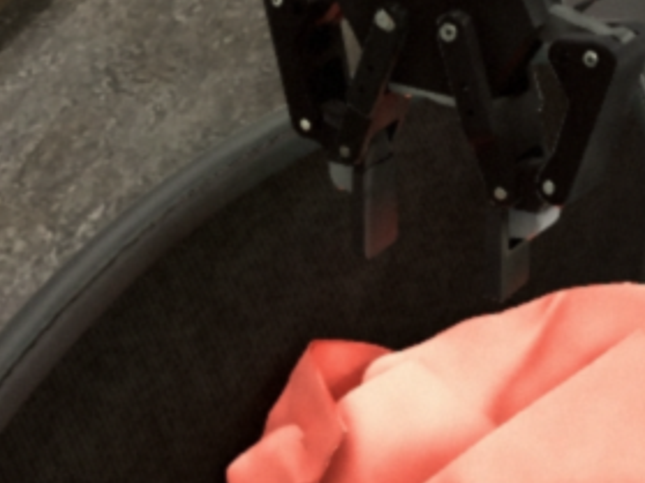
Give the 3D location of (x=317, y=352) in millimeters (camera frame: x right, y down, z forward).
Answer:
(-2, 49, 499)

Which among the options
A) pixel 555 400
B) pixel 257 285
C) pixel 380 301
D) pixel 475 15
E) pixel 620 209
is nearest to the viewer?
pixel 475 15

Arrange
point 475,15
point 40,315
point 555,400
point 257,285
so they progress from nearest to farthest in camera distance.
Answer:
1. point 475,15
2. point 40,315
3. point 555,400
4. point 257,285

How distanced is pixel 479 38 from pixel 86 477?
222mm

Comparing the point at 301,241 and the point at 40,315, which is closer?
the point at 40,315

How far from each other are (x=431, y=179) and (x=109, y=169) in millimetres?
1367

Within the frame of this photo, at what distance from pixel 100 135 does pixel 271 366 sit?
1.460m

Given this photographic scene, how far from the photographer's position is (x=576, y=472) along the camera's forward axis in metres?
0.450

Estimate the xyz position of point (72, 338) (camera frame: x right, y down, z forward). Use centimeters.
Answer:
(-9.5, 3.7, 43.6)

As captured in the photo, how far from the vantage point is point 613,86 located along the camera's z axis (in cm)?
34.7

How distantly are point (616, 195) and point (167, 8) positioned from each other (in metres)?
1.619

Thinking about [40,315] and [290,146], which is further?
[290,146]

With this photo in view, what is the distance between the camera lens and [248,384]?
19.44 inches

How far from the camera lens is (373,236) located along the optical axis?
1.436 ft

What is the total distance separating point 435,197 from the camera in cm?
54.3

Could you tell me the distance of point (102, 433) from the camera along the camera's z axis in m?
0.444

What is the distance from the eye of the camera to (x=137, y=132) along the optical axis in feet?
6.238

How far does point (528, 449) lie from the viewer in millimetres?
439

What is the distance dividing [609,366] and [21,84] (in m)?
1.670

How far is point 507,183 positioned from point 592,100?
0.045 metres

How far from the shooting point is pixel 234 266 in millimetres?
484

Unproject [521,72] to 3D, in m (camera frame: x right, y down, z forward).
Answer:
(0.066, -0.056, 0.378)
